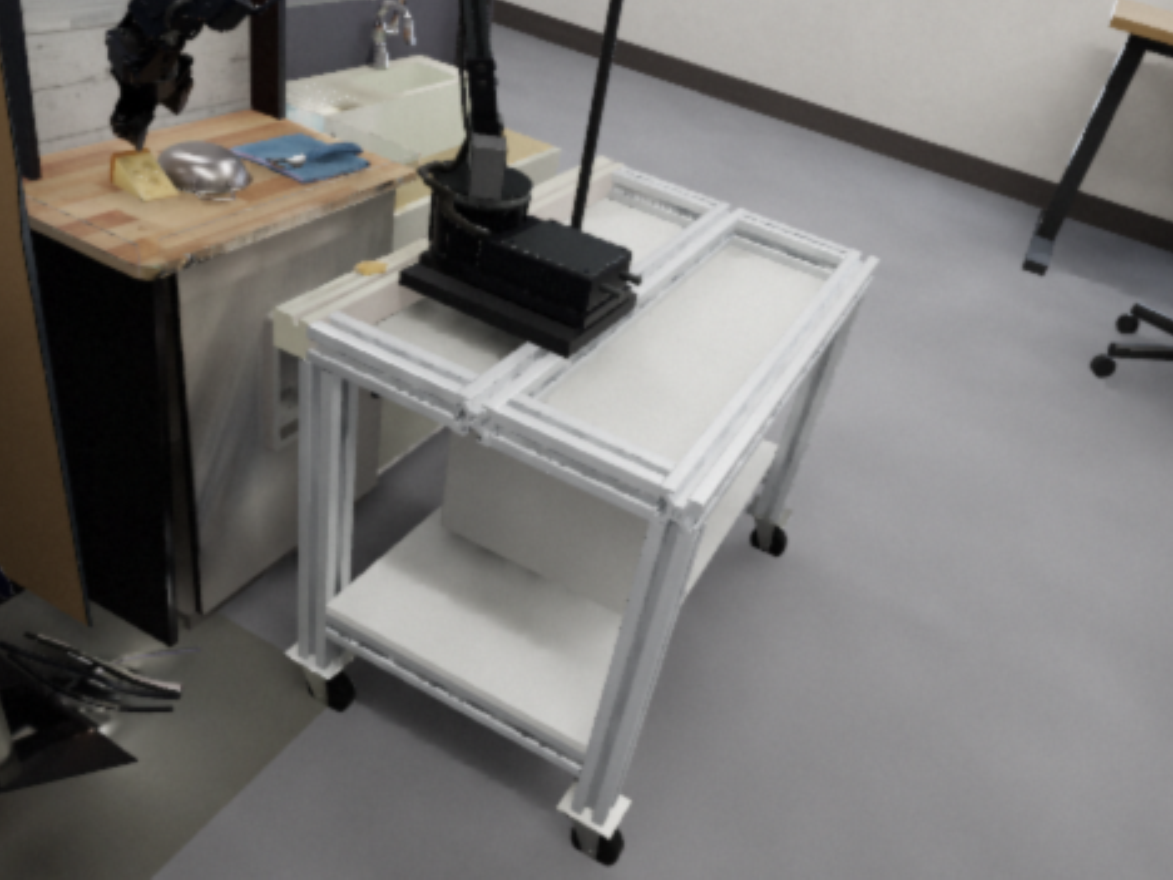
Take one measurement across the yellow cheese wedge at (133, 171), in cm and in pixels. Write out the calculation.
Real size ~ 5.9 cm
Endpoints: (119, 150), (154, 200)
Size in pixels = sqrt((154 - 119)**2 + (200 - 150)**2) = 61 px
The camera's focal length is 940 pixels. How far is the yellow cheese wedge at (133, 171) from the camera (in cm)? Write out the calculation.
Distance = focal length * real size / size in pixels = 940 * 5.9 / 61 = 90.9 cm
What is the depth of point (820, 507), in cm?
161.2
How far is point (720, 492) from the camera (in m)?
0.784
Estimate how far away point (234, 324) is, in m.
0.970
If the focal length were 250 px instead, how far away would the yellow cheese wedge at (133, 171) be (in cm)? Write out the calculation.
Distance = focal length * real size / size in pixels = 250 * 5.9 / 61 = 24.2 cm
